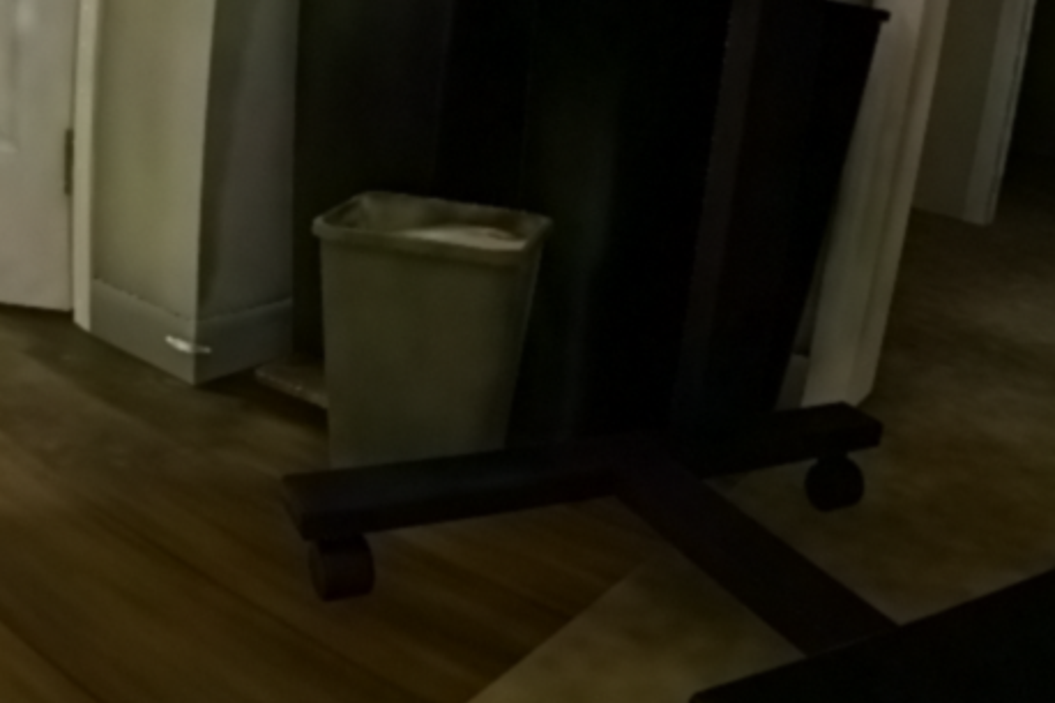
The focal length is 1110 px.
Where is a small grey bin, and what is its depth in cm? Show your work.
Position in the image: (390, 330)
Opposite edges: (325, 332), (527, 317)
Span in pixels = √((527 - 325)² + (332 - 317)²) = 203 px
Actual span ≈ 21.1 cm
Distance = focal length · actual span / span in pixels = 1110 · 21.1 / 203 = 115.4 cm
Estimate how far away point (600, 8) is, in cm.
115.6
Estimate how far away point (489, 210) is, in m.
1.182
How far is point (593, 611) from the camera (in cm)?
95.7
